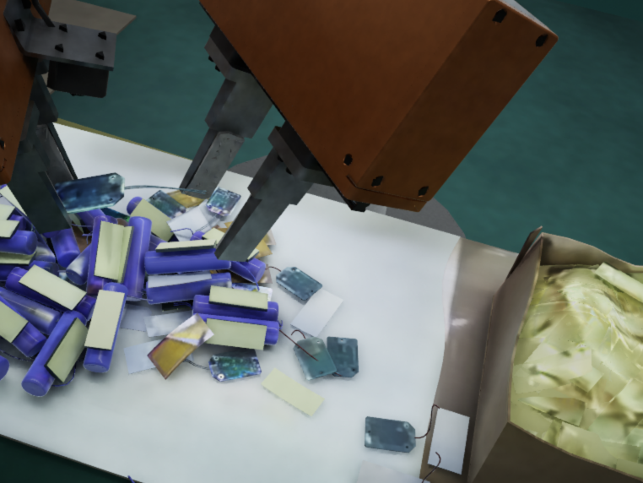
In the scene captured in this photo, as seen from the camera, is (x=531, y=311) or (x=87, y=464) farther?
(x=531, y=311)

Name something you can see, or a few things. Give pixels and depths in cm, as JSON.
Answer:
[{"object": "brown cardboard box", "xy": [521, 453], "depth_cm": 43.8}, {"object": "loose yellow strip", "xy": [302, 398], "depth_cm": 51.6}, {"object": "blue battery", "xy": [178, 262], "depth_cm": 54.8}, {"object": "dark blue slab", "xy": [97, 197], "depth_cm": 35.5}, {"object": "piled battery", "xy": [23, 238], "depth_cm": 53.4}]

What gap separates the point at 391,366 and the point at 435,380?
36mm

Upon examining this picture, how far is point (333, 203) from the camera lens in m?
0.677

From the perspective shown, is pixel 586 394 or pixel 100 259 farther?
pixel 100 259

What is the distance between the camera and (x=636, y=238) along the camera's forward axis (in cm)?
195.0

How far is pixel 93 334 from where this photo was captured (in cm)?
50.0

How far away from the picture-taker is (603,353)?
0.492 metres

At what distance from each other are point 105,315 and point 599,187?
1879 mm

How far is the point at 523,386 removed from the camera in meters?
0.490

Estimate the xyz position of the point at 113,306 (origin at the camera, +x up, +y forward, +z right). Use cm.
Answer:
(-4.8, 51.4, -15.2)

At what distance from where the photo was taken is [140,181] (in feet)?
2.173

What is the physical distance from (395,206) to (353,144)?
3.3cm

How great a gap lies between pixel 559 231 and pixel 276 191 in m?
1.753

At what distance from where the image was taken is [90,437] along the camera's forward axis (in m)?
0.474

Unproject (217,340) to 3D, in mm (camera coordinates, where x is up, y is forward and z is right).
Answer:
(-74, 523, -77)

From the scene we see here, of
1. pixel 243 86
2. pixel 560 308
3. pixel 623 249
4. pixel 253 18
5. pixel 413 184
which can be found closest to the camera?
pixel 413 184

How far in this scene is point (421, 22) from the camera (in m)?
0.233
